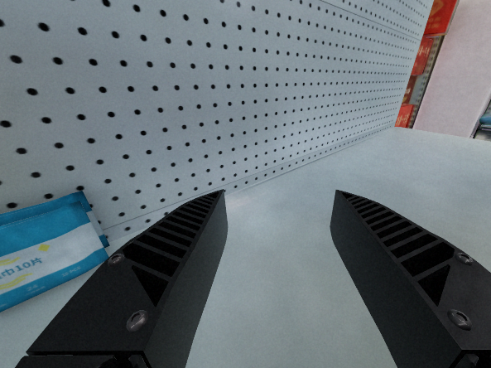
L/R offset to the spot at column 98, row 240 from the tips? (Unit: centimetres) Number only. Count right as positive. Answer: -18.8
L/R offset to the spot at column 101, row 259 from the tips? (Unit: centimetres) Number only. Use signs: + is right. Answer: -19.2
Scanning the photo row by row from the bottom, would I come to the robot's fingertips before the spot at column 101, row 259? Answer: no
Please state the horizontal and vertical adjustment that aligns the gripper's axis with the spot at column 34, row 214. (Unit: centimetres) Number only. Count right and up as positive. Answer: -22.4, -5.1
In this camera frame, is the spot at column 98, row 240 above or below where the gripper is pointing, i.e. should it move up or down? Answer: down
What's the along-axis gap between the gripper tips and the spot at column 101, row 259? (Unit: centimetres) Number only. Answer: 7.1
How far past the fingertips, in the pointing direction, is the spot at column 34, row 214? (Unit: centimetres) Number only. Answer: 6.2
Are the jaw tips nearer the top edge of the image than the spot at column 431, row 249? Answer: yes
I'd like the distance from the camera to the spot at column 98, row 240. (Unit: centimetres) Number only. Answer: 20.6
